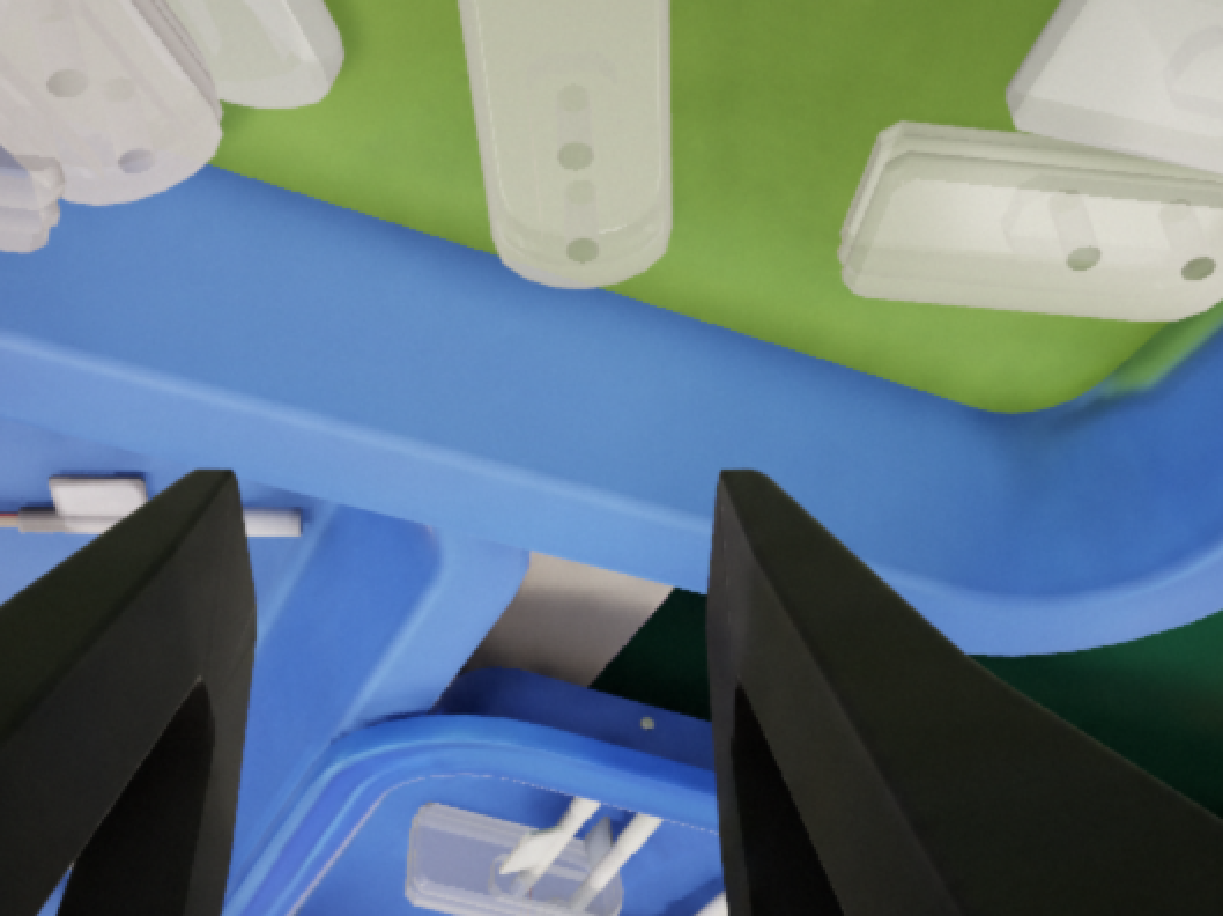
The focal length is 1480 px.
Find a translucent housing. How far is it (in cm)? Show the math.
Position in the image: (604, 100)
Edge pixels: (471, 97), (670, 82)
Size in pixels = √((670 - 471)² + (97 - 82)²) = 200 px
Real size ≈ 2.1 cm
Depth = focal length · real size / size in pixels = 1480 · 2.1 / 200 = 15.5 cm
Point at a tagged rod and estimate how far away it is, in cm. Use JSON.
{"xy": [84, 510], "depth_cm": 25.2}
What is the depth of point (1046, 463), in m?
0.21
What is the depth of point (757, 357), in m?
0.20
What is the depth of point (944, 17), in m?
0.16
